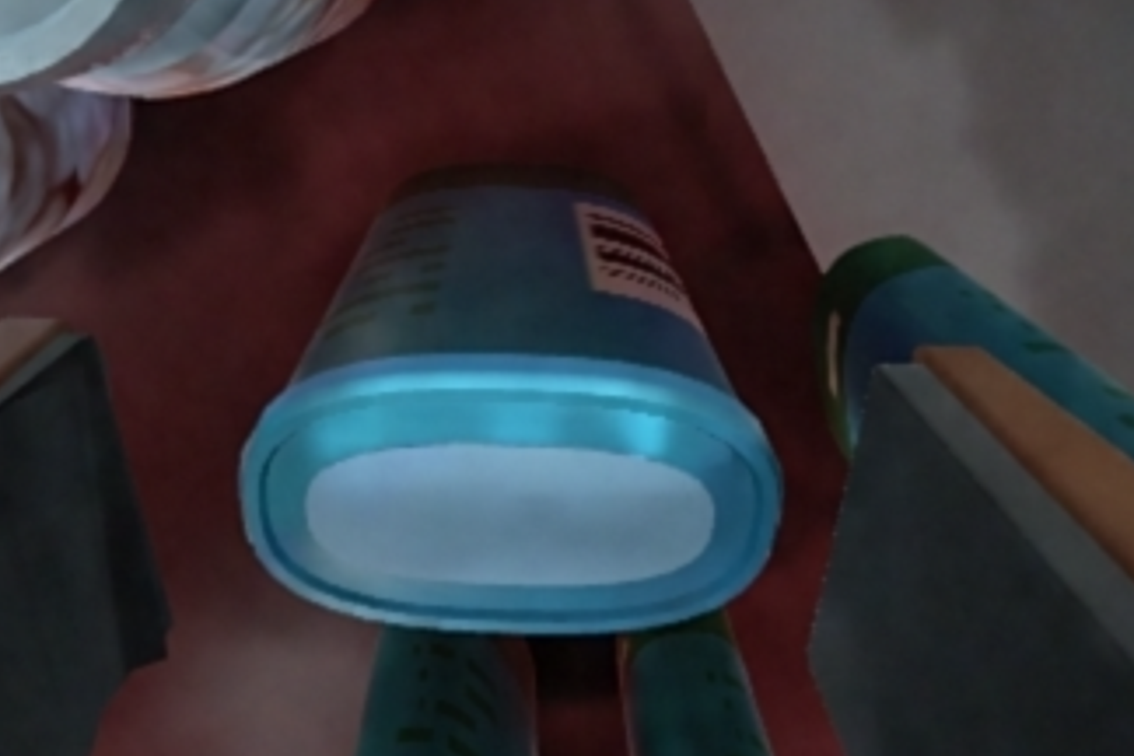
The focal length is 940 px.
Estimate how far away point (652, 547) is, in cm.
7.0
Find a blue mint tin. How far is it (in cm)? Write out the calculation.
Location: (551, 330)
Opposite edges: (287, 385), (745, 408)
Size in pixels = √((745 - 287)² + (408 - 385)²) = 459 px
Physical size ≈ 3.3 cm
Distance = focal length · physical size / size in pixels = 940 · 3.3 / 459 = 6.8 cm
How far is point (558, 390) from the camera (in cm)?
6.4
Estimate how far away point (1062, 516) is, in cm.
4.5
